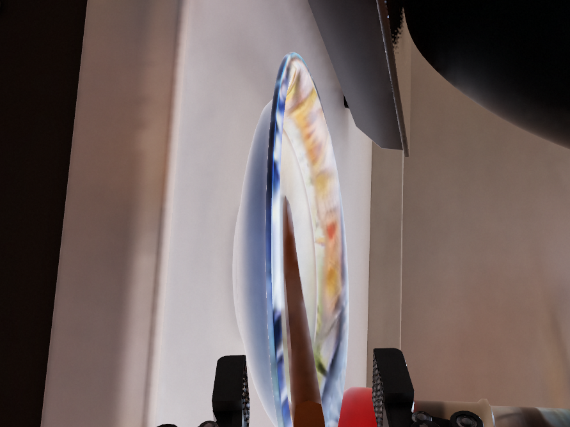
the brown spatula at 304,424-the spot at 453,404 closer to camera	The brown spatula at 304,424.
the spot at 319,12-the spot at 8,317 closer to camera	The spot at 8,317.
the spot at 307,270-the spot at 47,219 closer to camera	The spot at 47,219.
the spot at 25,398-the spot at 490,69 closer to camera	The spot at 25,398.
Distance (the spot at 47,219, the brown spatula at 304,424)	139 mm.
